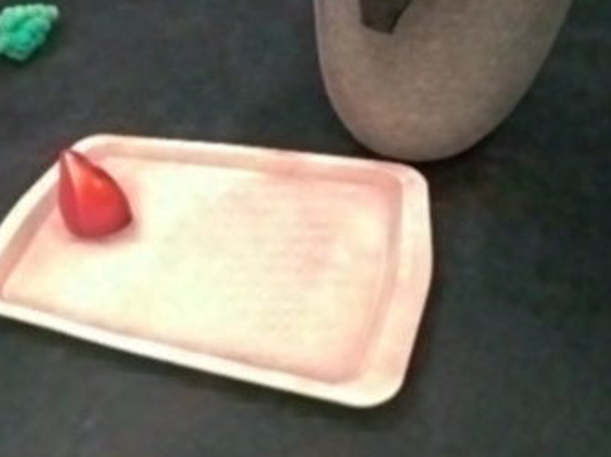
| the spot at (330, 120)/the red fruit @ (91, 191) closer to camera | red fruit @ (91, 191) |
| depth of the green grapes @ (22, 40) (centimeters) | 42.5 |
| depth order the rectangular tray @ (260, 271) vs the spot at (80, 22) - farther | spot at (80, 22) |
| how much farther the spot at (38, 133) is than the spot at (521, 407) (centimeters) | 13.7 |
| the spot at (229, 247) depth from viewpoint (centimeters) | 28.3 |
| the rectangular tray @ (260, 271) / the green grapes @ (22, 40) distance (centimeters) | 32.0 |
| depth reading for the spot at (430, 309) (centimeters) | 26.1 |
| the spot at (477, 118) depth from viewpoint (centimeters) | 29.9 |
